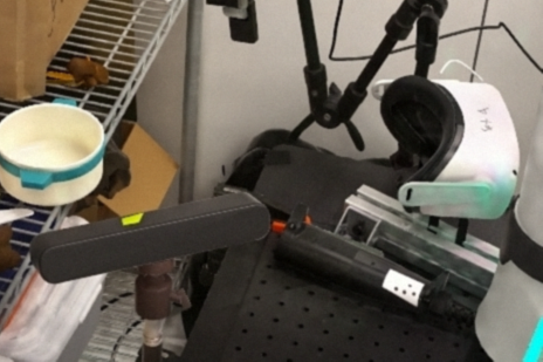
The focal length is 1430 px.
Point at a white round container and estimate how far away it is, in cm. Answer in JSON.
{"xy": [57, 152], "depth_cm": 169.9}
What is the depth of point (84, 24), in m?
2.341
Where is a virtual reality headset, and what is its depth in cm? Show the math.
Position in the image: (440, 124)
Opposite edges: (435, 79), (469, 217)
Size in pixels = √((469 − 435)² + (217 − 79)²) = 142 px
Physical size ≈ 15.6 cm
Distance from the camera = focal length × physical size / size in pixels = 1430 × 15.6 / 142 = 157.1 cm
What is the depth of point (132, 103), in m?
2.396
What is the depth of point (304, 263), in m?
1.463
